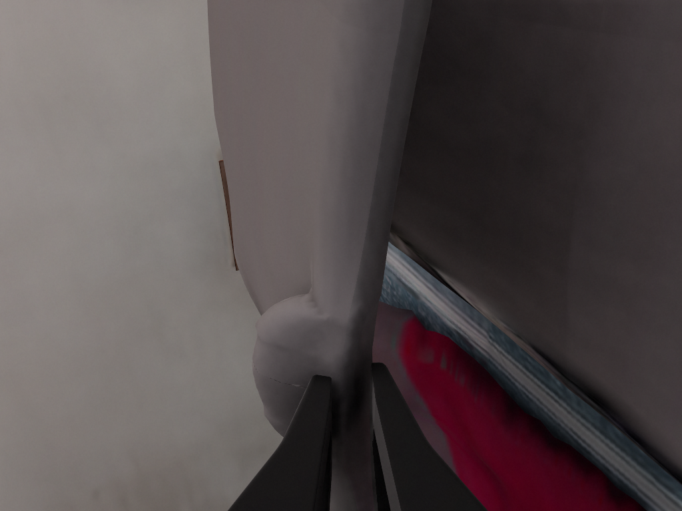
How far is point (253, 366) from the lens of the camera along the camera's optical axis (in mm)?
131

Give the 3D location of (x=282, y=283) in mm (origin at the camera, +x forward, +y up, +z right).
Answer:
(144, -7, -15)

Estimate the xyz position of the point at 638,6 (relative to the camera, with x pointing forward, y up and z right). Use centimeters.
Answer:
(13.0, 5.9, 7.0)

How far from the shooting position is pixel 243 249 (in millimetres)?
228

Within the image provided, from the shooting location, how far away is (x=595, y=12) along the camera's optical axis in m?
0.139

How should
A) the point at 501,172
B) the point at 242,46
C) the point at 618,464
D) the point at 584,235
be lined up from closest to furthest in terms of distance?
the point at 242,46 < the point at 584,235 < the point at 501,172 < the point at 618,464

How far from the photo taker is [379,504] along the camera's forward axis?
0.380ft

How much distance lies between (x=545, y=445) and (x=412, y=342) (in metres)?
0.124

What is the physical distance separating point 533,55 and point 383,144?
0.088m

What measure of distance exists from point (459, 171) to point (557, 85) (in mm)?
60

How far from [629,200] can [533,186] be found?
33 mm

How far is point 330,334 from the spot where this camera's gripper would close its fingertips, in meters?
0.023

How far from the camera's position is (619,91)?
0.142 m

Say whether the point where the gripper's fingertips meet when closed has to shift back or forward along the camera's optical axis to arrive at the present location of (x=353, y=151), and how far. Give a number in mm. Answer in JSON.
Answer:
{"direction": "back", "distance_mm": 37}

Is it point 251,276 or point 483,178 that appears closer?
point 483,178

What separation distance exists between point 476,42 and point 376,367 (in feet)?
0.374

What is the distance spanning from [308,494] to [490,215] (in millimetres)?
147

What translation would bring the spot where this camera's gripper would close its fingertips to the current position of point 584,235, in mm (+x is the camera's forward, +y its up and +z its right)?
(36, 36, 73)

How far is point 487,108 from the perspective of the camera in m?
0.185

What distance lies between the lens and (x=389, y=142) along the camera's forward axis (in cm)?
9.8

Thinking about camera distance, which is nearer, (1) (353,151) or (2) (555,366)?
(1) (353,151)

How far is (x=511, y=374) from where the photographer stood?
1.299 ft

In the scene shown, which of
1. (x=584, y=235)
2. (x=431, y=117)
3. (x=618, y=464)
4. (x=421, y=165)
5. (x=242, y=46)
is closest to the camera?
(x=242, y=46)

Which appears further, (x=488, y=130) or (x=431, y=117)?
(x=431, y=117)

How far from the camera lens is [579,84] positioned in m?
0.150

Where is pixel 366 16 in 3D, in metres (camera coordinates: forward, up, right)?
(0.085, 0.037, 0.004)

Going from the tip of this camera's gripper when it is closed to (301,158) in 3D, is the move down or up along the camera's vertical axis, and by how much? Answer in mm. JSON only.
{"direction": "up", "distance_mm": 50}
